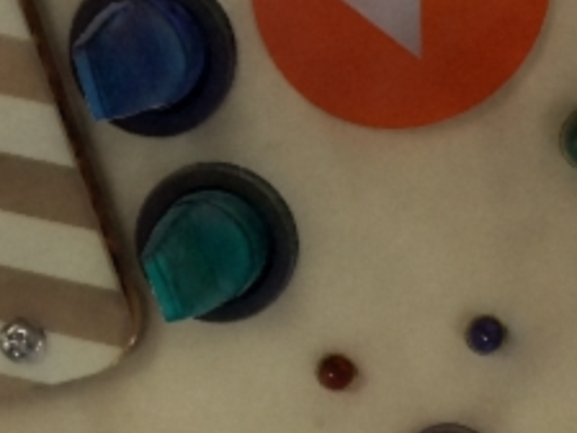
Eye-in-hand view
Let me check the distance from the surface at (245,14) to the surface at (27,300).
~51 millimeters
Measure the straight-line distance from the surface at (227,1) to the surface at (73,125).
~28 millimeters
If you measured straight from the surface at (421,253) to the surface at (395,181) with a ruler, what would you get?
~11 millimeters
